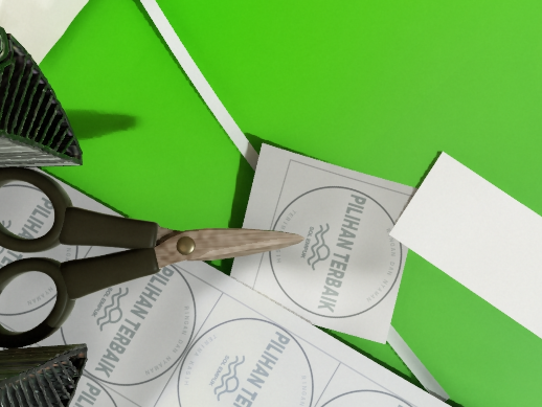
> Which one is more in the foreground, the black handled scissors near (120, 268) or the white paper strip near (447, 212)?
The black handled scissors
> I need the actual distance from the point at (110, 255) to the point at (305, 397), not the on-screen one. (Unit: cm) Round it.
9 cm
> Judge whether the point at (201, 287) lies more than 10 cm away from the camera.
Yes
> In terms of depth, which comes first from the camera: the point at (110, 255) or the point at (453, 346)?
The point at (110, 255)
